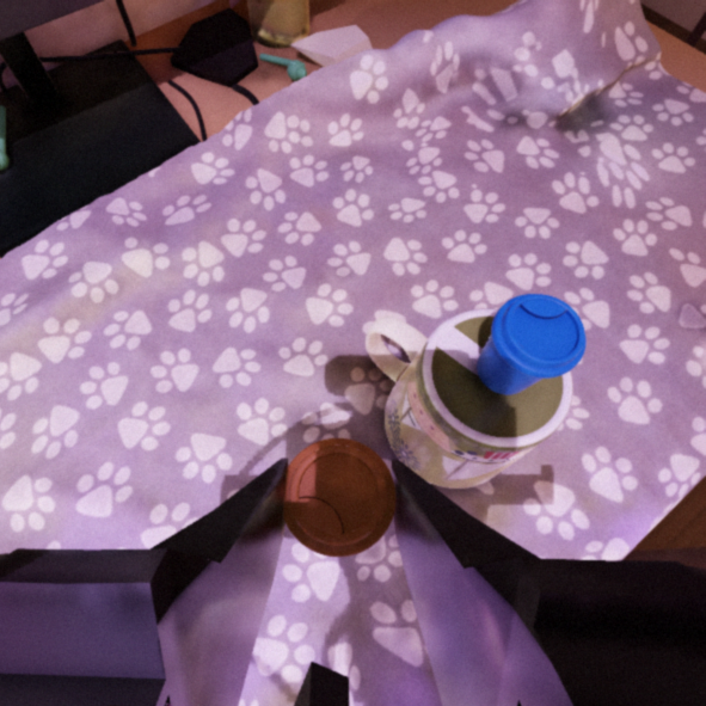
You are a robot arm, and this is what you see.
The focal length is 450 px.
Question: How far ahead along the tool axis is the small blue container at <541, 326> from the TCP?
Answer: 2.5 in.

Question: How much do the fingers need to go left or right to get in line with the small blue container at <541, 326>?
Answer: Right 3.3 in.

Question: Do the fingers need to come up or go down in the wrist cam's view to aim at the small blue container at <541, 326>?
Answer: Up.

